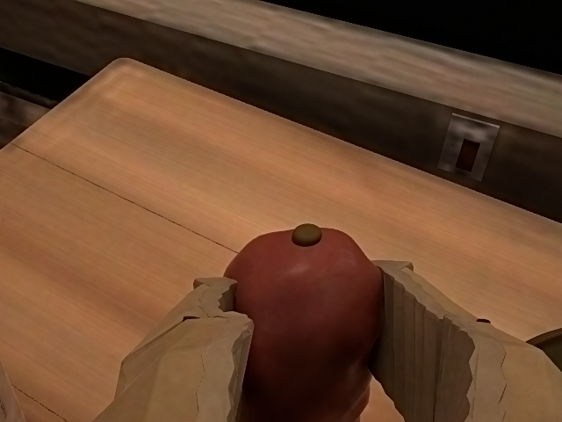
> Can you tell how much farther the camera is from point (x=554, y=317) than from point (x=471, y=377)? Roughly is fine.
33 centimetres
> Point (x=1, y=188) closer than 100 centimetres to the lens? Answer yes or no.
Yes
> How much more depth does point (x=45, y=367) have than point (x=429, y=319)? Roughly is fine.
27 centimetres
